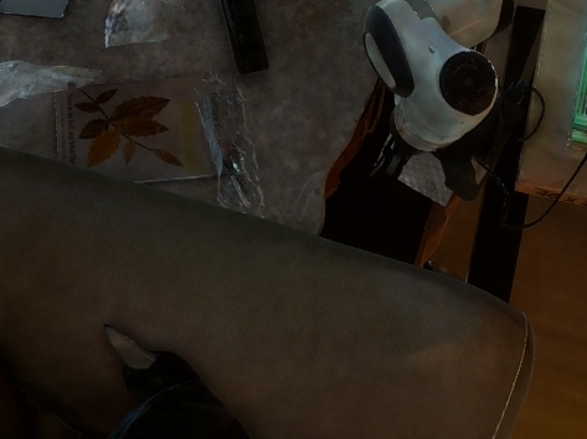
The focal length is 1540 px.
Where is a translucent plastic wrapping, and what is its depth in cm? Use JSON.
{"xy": [30, 75], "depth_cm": 202.2}
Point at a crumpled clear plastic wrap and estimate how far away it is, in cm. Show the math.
Position in the image: (220, 94)
Endpoints: (202, 145), (249, 137)
Size in pixels = sqrt((249 - 202)**2 + (145 - 137)**2) = 48 px
Actual size ~ 6.4 cm
Distance = focal length * actual size / size in pixels = 1540 * 6.4 / 48 = 205.3 cm
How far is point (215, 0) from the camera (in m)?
2.124
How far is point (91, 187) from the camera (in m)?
1.869
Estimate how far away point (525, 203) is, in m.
2.540
